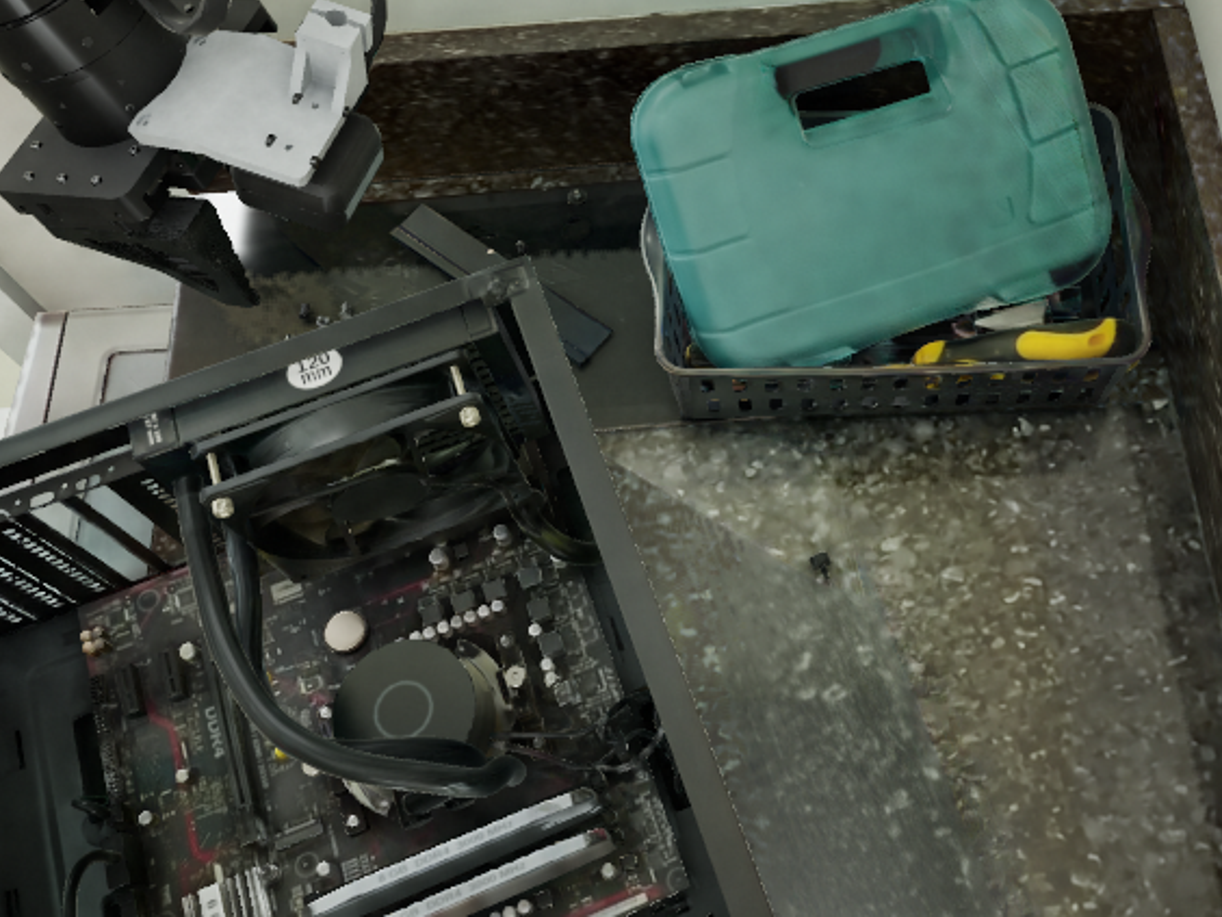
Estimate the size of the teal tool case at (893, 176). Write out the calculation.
Actual size ≈ 23.8 cm
Opposite edges: (661, 244), (1091, 120)
Size in the image = √((1091 − 661)² + (244 − 120)²) = 448 px
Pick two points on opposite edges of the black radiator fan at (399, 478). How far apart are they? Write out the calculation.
Actual size ≈ 12.9 cm
Opposite edges: (238, 536), (513, 438)
Size in the image = √((513 − 238)² + (536 − 438)²) = 292 px
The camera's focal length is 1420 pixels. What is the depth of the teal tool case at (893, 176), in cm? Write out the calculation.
Depth = focal length × actual size ÷ size in the image = 1420 × 23.8 ÷ 448 = 75.4 cm
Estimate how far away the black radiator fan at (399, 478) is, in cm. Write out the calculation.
Depth = focal length × actual size ÷ size in the image = 1420 × 12.9 ÷ 292 = 62.7 cm
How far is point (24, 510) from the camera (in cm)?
63.7
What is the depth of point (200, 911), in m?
0.66
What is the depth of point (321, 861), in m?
0.67
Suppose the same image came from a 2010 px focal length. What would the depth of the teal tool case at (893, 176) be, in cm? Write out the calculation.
Depth = focal length × actual size ÷ size in the image = 2010 × 23.8 ÷ 448 = 106.8 cm
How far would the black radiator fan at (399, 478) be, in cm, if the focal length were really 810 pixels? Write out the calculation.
Depth = focal length × actual size ÷ size in the image = 810 × 12.9 ÷ 292 = 35.8 cm
